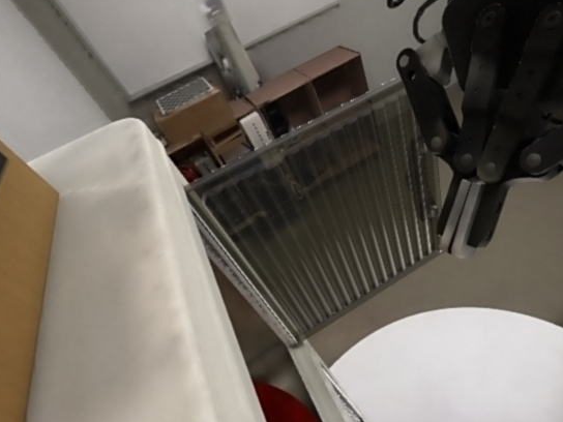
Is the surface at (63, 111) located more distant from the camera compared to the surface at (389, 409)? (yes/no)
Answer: Yes.
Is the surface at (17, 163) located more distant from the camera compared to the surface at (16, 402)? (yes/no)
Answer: Yes.
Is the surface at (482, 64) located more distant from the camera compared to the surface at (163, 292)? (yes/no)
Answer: Yes.
